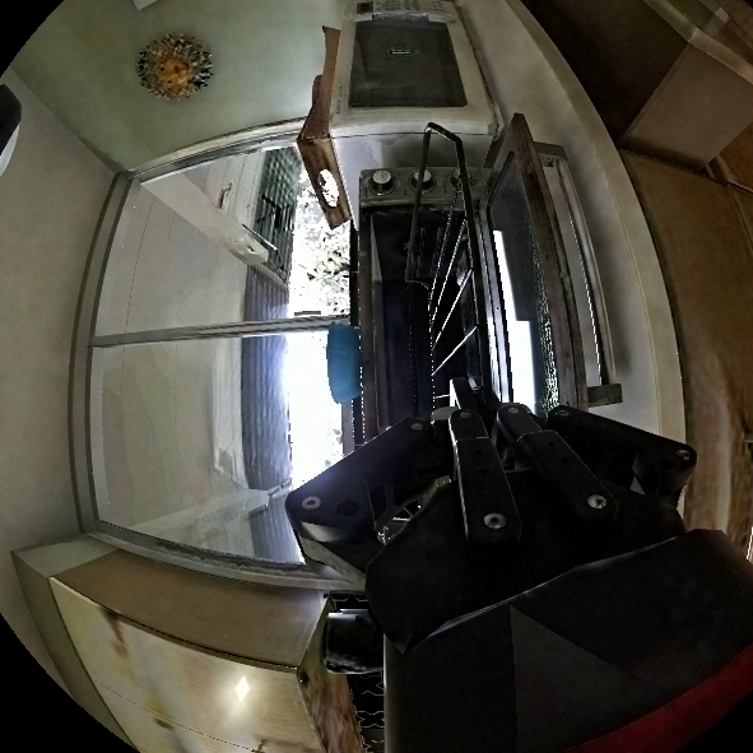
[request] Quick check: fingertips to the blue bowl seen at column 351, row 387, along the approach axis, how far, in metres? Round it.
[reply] approximately 0.25 m
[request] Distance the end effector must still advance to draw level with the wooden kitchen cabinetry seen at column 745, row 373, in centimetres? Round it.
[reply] approximately 4 cm
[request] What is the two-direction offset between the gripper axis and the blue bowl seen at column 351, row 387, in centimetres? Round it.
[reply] left by 10 cm, down by 10 cm
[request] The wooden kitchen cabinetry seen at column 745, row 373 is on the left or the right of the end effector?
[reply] right
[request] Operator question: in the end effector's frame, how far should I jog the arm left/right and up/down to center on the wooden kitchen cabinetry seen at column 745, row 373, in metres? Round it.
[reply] right by 0.33 m, down by 0.02 m
